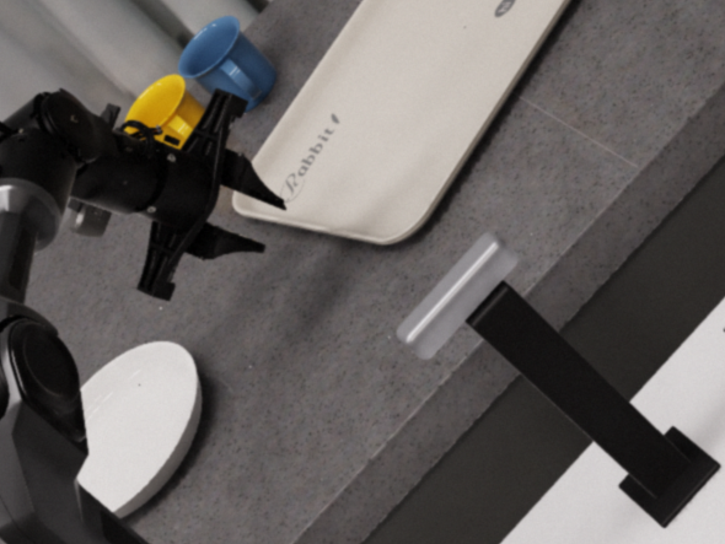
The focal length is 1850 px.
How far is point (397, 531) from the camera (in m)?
1.452
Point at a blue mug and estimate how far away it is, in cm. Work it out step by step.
Location: (218, 46)
Endpoints: (196, 34), (262, 101)
Apparent span = sqrt((262 - 196)^2 + (101 - 34)^2) = 94 px
Real span: about 9.5 cm
Distance from the camera = focal length * real span / apparent span = 1850 * 9.5 / 94 = 187.0 cm
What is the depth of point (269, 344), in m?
1.542
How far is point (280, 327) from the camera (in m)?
1.547
